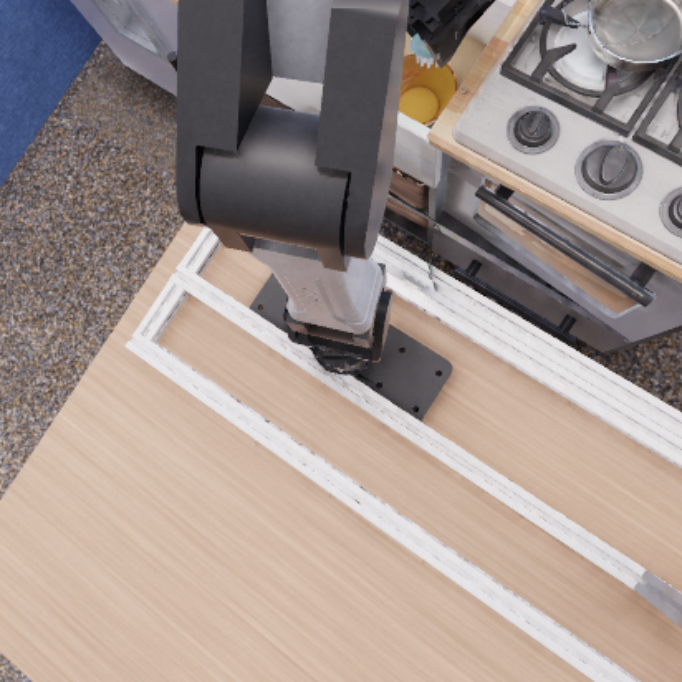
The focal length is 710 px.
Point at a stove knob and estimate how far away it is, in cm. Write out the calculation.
Position in the image: (616, 174)
Endpoints: (592, 150), (628, 186)
Span in the image = sqrt((628 - 592)**2 + (186 - 150)**2) = 51 px
Physical span ~ 4.7 cm
Depth = focal length * physical span / span in the image = 710 * 4.7 / 51 = 65.4 cm
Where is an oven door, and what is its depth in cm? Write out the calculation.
Position in the image: (591, 330)
Endpoints: (432, 240), (614, 349)
Span in the image = sqrt((614 - 432)**2 + (349 - 240)**2) = 212 px
Physical span ~ 31.6 cm
Depth = focal length * physical span / span in the image = 710 * 31.6 / 212 = 105.8 cm
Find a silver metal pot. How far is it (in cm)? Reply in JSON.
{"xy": [636, 22], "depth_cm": 66.6}
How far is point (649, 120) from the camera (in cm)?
65.8
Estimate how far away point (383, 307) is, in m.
0.57
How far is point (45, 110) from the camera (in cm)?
136.6
